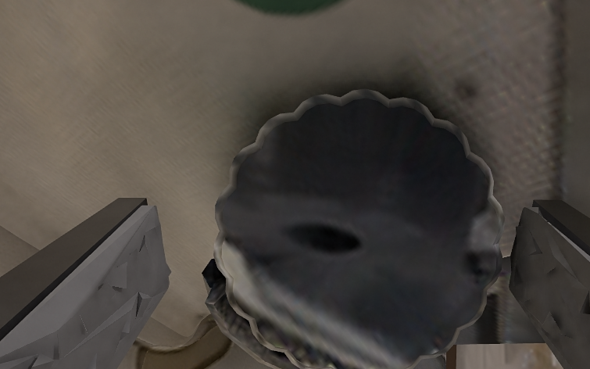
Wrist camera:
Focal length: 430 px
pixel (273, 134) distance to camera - 0.063m
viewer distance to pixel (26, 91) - 0.099m
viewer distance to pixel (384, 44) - 0.066m
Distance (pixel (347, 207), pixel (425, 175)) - 0.012m
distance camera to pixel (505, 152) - 0.075m
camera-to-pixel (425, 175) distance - 0.061m
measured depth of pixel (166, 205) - 0.115m
